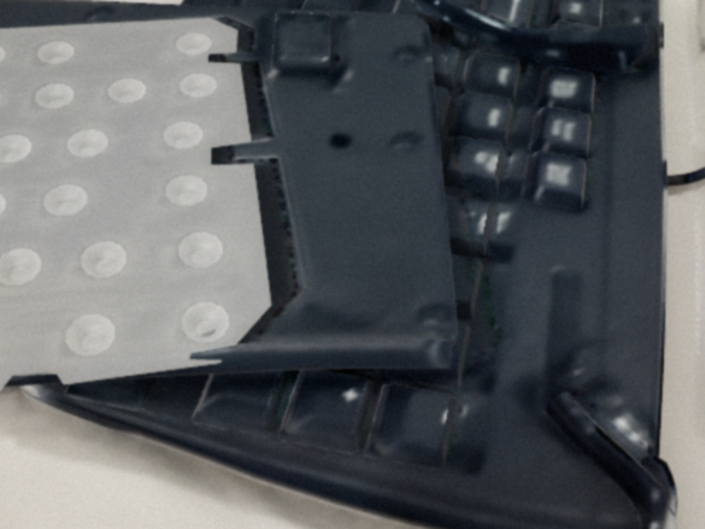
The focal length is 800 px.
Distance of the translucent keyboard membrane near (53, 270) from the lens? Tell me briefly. The z-distance from the camera to the translucent keyboard membrane near (53, 270) is 176 mm.
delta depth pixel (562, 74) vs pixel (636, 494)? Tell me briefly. Along the optical axis, pixel (562, 74) is offset behind pixel (636, 494) by 78 mm.
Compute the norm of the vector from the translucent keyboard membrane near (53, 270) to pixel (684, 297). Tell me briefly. From the translucent keyboard membrane near (53, 270) to pixel (684, 297) it is 167 mm.
